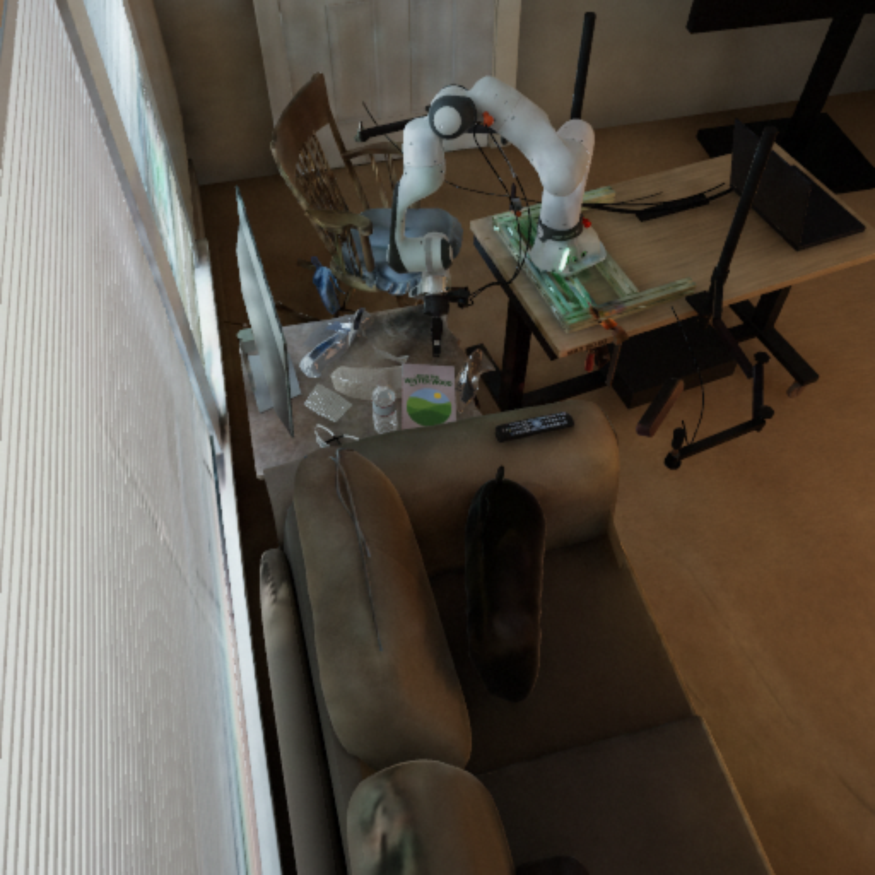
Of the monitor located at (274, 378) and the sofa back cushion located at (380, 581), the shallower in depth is the sofa back cushion.
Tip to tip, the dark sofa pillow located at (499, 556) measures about 50 cm.
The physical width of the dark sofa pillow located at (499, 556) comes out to 18 cm.
